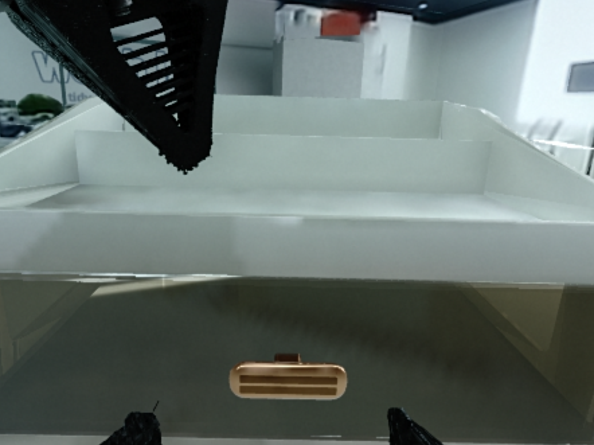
Question: Depth reading at the point at column 85, row 20 (inches)?
Answer: 3.4

Question: The point at column 575, row 239 or the point at column 484, row 149: which one is nearer the camera?
Answer: point at column 575, row 239

Question: What's the length of the vector from the point at column 85, row 20 to the point at column 31, row 187 (inches)?
Answer: 3.4

Question: Using depth, how far is the point at column 213, row 166 from the point at column 362, row 221 (inches)?
Answer: 4.2

Question: From where this photo was taken, how far away is the point at column 362, row 221 (inches)?
Answer: 3.7

